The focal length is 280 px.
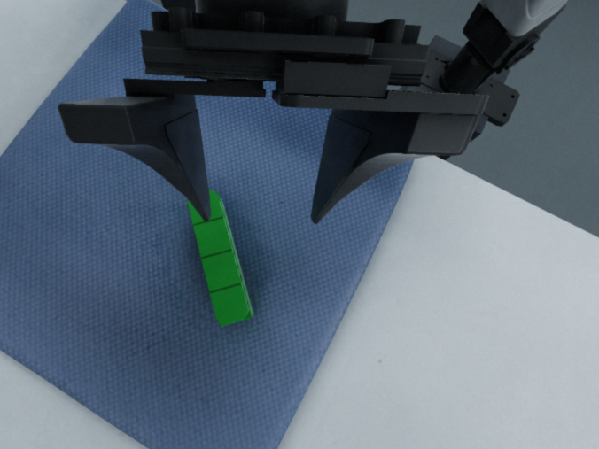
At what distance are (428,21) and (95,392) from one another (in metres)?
1.86

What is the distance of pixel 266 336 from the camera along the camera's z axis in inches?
11.27

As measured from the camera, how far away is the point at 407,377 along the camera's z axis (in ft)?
1.05

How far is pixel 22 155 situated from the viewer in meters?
0.30

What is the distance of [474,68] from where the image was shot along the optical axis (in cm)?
46.9

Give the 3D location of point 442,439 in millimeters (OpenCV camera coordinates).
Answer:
(152, 241, 309)

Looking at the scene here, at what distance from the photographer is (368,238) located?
333 mm

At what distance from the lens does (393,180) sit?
358 millimetres

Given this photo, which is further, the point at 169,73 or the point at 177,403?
the point at 177,403

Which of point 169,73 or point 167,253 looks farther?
point 167,253

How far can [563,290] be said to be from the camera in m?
0.38

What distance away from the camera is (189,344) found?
272mm

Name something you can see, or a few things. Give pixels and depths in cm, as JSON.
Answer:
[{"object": "green block", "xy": [221, 245], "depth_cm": 24.8}]

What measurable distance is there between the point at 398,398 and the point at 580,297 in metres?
0.26

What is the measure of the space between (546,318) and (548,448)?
0.463 feet

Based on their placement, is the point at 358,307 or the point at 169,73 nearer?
the point at 169,73

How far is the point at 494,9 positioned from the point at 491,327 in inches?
14.89

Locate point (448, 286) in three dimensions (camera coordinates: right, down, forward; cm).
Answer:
(17.4, 8.0, 35.7)
